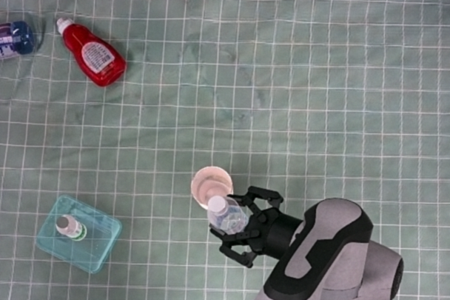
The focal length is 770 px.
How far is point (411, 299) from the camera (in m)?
1.561
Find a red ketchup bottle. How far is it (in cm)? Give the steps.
Location: (75, 38)
Opposite edges: (66, 28), (117, 79)
Apparent size = √((117 - 66)² + (79 - 28)²) = 72 px
Real size ≈ 14.8 cm
Distance from the camera = focal length × real size / apparent size = 770 × 14.8 / 72 = 158.3 cm
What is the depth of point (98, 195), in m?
1.590
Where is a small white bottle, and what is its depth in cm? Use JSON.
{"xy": [67, 229], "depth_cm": 141.7}
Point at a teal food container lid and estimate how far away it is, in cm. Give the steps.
Location: (84, 255)
Opposite edges: (47, 217), (112, 250)
Apparent size = √((112 - 47)² + (250 - 217)²) = 73 px
Real size ≈ 14.5 cm
Distance from the camera = focal length × real size / apparent size = 770 × 14.5 / 73 = 152.9 cm
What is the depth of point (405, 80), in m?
1.646
